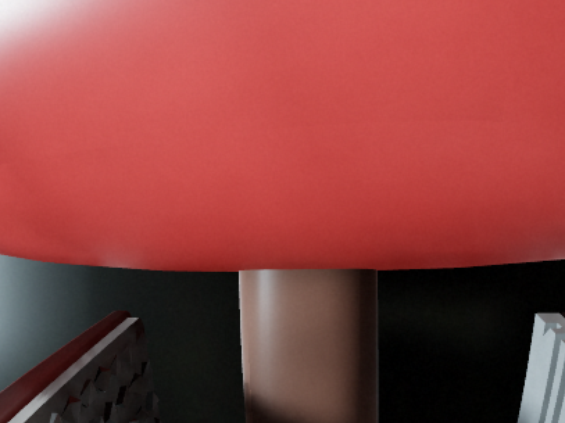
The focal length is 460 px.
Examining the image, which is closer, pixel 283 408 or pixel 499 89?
pixel 499 89

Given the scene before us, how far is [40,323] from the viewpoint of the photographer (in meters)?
0.103

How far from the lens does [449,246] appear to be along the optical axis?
0.043 m

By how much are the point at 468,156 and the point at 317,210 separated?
14mm

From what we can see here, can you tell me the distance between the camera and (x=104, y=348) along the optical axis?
58mm

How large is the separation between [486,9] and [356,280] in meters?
0.035

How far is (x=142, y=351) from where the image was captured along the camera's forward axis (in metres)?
0.068

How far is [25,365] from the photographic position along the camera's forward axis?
10.1 centimetres

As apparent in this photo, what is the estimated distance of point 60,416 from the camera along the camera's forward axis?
0.046 meters

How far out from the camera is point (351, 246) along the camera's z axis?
0.045 m

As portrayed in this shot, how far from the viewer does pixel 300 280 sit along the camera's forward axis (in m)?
0.054

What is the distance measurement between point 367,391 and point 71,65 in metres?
0.048

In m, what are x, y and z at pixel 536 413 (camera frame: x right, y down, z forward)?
(0.037, 0.029, 0.055)

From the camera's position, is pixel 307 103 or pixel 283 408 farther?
pixel 283 408

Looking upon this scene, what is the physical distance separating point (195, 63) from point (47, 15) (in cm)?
1.4

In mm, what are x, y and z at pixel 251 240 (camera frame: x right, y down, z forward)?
(-3, 3, 45)

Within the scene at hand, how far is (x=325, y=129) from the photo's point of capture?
0.110ft

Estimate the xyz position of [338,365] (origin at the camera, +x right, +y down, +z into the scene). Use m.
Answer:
(0.006, 0.018, 0.052)
